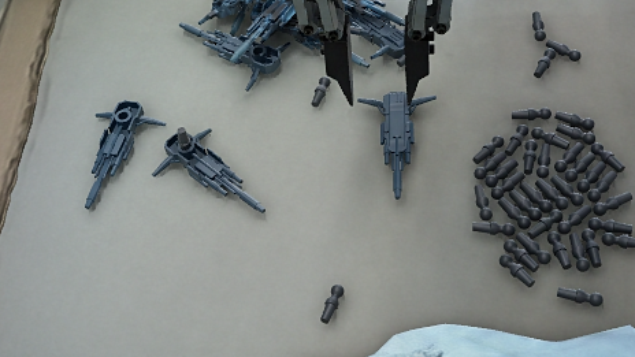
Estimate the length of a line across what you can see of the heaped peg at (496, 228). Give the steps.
Real size ≈ 2.3 cm
Edges: (472, 226), (515, 230)
Size in the image = √((515 − 472)² + (230 − 226)²) = 43 px
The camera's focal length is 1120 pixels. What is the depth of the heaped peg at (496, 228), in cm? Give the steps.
Distance = focal length × real size ÷ size in the image = 1120 × 2.3 ÷ 43 = 59.9 cm
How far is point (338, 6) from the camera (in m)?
0.589
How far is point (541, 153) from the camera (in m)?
0.639
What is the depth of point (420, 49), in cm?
58.7
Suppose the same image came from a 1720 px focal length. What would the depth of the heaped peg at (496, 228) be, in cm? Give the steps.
Distance = focal length × real size ÷ size in the image = 1720 × 2.3 ÷ 43 = 92.0 cm
